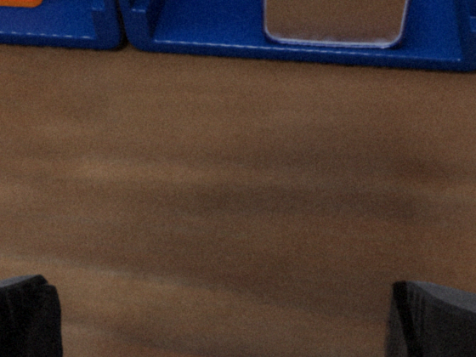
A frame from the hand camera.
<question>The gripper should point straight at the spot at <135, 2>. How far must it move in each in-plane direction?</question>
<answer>left 3.2cm, up 3.3cm</answer>
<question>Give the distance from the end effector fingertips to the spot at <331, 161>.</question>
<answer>8.4cm</answer>
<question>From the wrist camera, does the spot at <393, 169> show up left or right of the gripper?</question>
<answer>right</answer>
